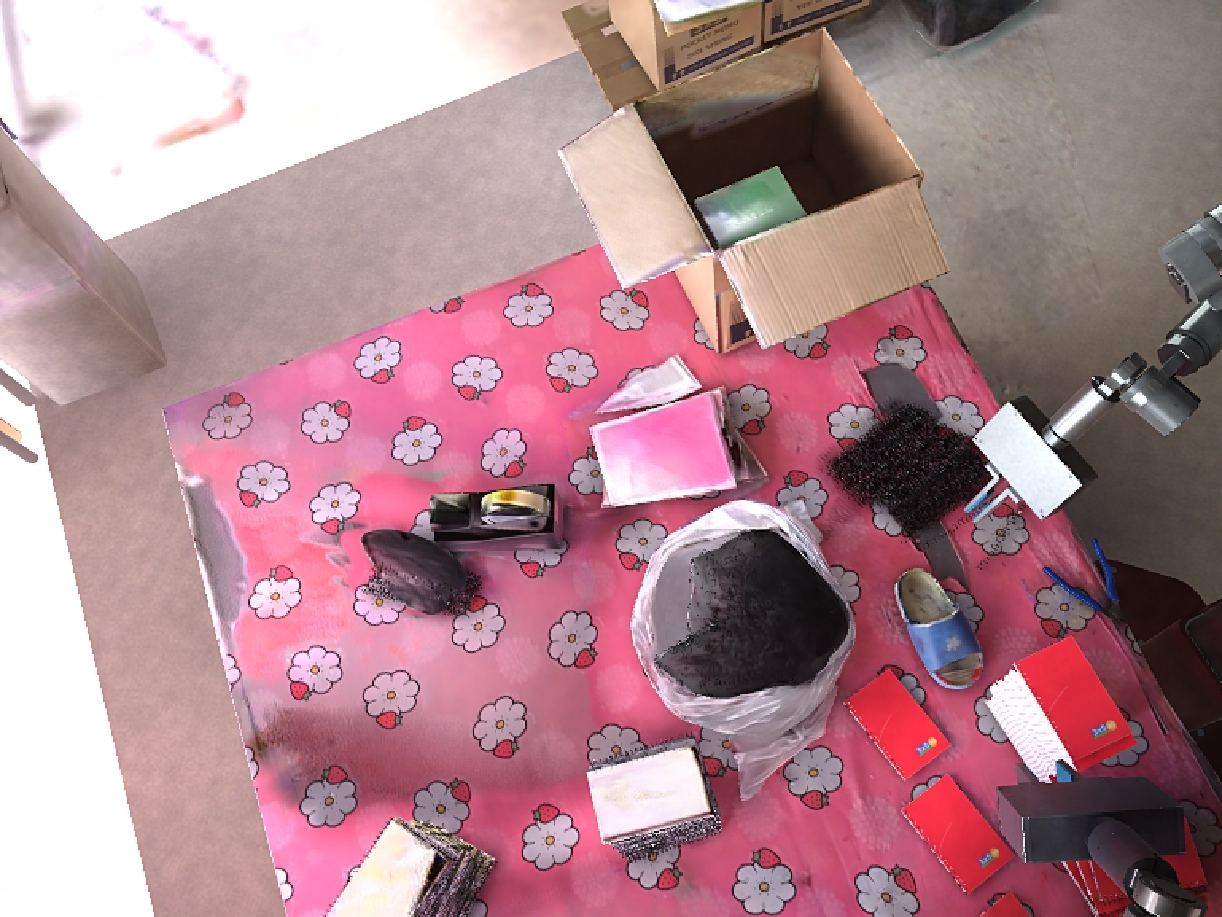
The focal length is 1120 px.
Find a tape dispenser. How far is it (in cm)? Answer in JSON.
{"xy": [490, 513], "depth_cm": 161.6}
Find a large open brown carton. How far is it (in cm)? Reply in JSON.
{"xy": [885, 212], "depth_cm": 151.0}
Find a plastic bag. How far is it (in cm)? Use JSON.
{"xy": [785, 717], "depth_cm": 149.2}
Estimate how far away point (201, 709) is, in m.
2.50
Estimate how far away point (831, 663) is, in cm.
152.7
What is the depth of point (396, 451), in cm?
176.8
